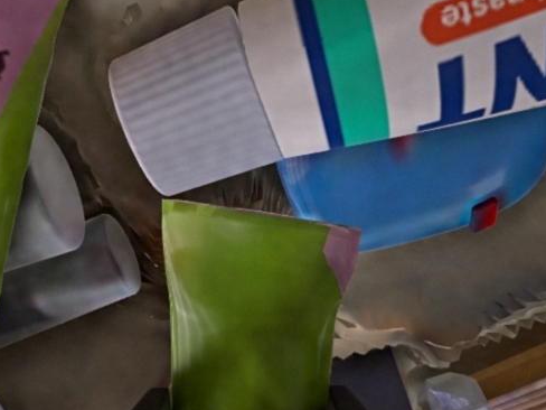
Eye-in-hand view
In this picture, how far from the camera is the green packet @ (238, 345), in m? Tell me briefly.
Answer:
Somewhere near 0.096 metres.
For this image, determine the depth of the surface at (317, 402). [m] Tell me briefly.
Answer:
0.100 metres or so.
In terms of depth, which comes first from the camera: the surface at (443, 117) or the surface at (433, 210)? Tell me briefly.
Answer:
The surface at (443, 117) is in front.
